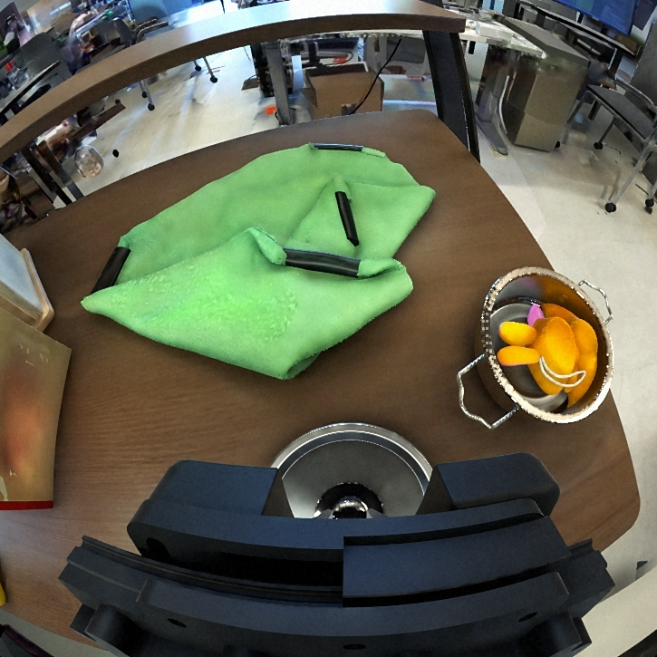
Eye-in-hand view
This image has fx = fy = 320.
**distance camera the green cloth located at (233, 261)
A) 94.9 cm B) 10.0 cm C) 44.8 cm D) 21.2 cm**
D

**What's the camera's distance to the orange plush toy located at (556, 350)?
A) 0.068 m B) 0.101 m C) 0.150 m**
C

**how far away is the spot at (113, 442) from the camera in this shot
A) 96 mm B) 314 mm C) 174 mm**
C

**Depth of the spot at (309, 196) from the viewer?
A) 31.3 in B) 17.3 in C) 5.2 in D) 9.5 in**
D

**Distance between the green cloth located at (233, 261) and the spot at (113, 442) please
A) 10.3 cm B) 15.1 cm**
B

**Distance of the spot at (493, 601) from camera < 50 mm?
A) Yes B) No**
A

